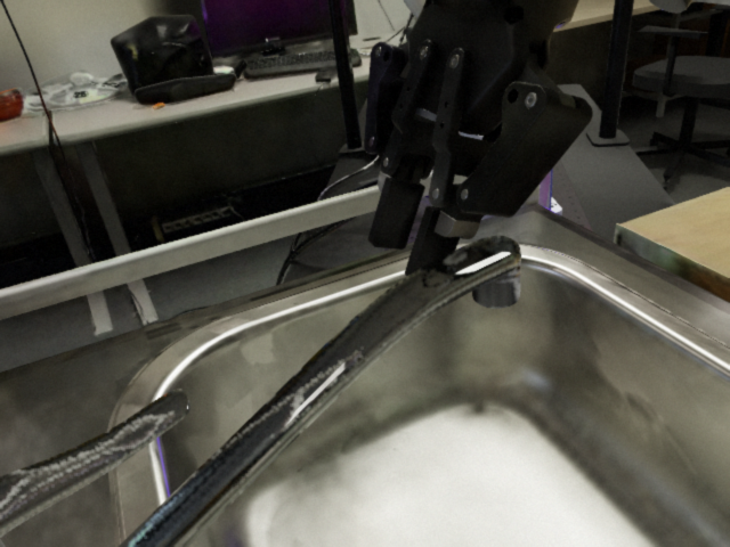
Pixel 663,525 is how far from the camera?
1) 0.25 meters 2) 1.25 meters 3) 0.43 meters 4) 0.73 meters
3) 0.43 meters
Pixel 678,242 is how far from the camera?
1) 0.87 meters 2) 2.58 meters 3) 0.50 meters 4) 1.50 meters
3) 0.50 meters
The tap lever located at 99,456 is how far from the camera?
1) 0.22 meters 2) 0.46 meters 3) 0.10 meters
1) 0.22 meters
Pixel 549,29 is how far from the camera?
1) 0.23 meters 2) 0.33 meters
1) 0.23 meters
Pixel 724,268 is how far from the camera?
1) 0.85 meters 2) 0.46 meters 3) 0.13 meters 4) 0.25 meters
2) 0.46 meters
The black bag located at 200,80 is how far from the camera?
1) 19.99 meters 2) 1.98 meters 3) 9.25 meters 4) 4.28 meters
2) 1.98 meters
